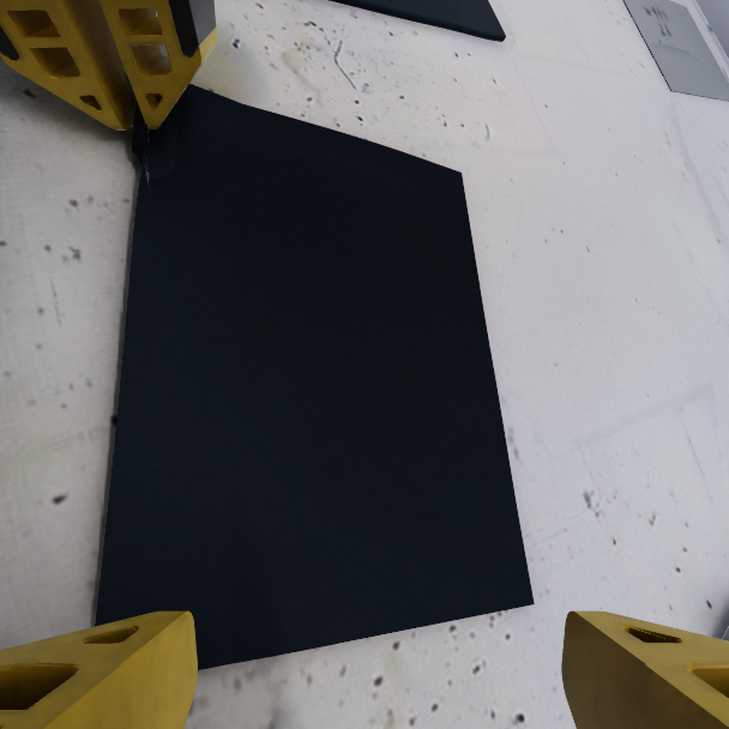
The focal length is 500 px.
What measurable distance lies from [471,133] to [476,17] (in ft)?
0.34

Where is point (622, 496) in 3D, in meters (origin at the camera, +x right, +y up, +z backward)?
(0.131, -0.067, -0.254)

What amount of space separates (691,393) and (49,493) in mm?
340

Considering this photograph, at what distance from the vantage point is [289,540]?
0.17 m

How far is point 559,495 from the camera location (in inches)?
9.26

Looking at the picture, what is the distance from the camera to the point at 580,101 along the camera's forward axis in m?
0.37

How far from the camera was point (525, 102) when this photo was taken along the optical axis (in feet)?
1.10

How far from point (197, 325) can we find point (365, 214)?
0.326 feet

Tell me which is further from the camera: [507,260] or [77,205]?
[507,260]

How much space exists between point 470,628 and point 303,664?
0.221 ft

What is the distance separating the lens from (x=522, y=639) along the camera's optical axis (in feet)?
0.66

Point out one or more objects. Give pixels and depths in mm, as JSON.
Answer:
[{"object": "black sheet", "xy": [361, 303], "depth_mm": 216}, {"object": "gray card", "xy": [699, 72], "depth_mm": 507}]

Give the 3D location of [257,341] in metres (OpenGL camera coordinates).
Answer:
(-0.040, 0.009, -0.188)

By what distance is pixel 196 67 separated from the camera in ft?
0.54

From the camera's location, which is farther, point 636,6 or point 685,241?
point 636,6

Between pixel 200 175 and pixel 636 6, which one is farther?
pixel 636 6

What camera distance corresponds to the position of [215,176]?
0.20 metres

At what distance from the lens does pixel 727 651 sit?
0.06 m
